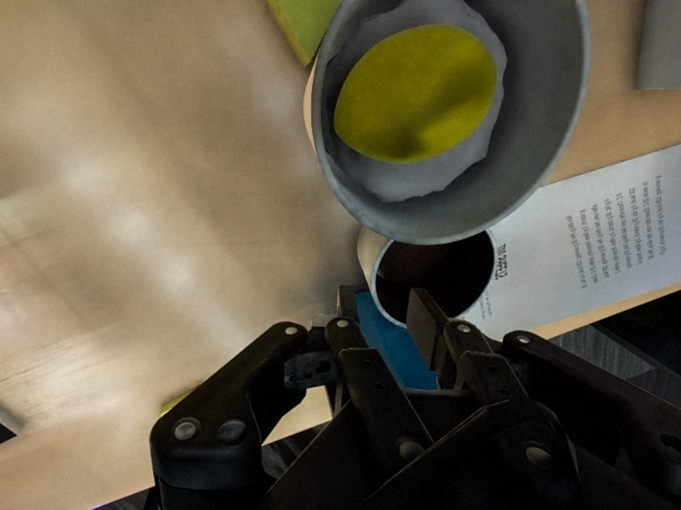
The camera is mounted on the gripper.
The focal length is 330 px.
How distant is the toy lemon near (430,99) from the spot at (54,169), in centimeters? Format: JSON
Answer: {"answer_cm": 22.1}
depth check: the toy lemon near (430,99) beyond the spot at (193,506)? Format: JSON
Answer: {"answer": true}
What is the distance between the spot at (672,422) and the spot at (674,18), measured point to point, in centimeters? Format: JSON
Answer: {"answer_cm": 25.1}
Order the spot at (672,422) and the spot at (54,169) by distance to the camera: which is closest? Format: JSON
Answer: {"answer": "spot at (672,422)"}
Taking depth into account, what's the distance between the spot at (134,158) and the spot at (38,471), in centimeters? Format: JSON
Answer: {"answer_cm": 30.6}
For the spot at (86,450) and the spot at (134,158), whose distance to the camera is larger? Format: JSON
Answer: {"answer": "spot at (86,450)"}
